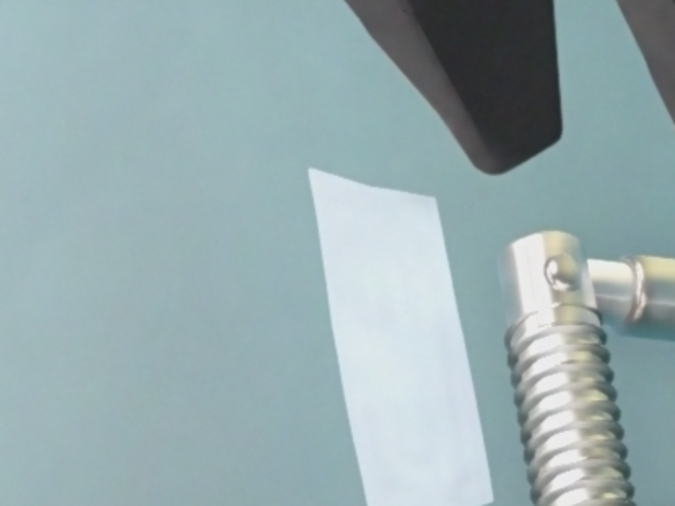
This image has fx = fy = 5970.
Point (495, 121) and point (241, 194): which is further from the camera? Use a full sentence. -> Between point (495, 121) and point (241, 194), the one lying at greater depth is point (241, 194).
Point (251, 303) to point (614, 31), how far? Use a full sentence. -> In the real scene, point (251, 303) and point (614, 31) are separated by 0.070 meters, point to point.
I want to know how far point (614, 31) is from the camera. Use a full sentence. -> The picture puts point (614, 31) at a depth of 0.870 meters.
